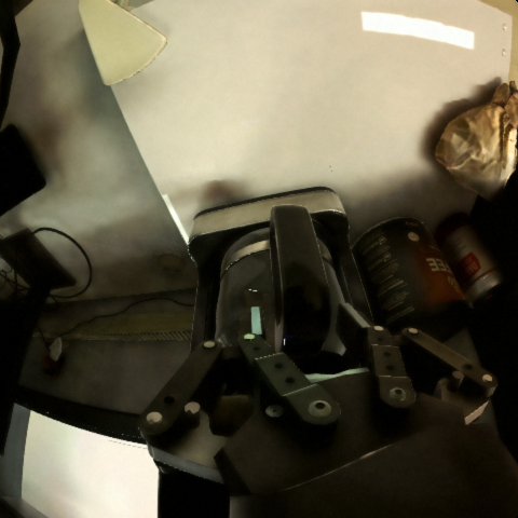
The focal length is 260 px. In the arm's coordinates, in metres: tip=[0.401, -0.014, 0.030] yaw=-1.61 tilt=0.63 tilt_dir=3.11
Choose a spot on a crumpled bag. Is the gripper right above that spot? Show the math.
Crumpled bag: at (487, 172)
Spot straight below the gripper: (282, 208)
Gap right in the image ≈ 0.252 m
Gap up in the image ≈ 0.062 m
Image right, in the arm's axes = (cos(yaw), sin(yaw)) = (cos(-1.61), sin(-1.61)) = (-0.039, -0.999)
Image up, in the arm's axes = (-sin(yaw), cos(yaw)) = (0.999, -0.039)
Move = gap right · image right + gap up · image up = 0.252 · (-0.039, -0.999) + 0.062 · (0.999, -0.039) = (0.052, -0.254) m
Target = tip + move = (0.401, -0.014) + (0.052, -0.254) = (0.453, -0.268) m
Distance to move = √(0.052² + (-0.254)²) = 0.259 m
Lined up (within 0.02 m)? 0.259 ≥ 0.02, so no
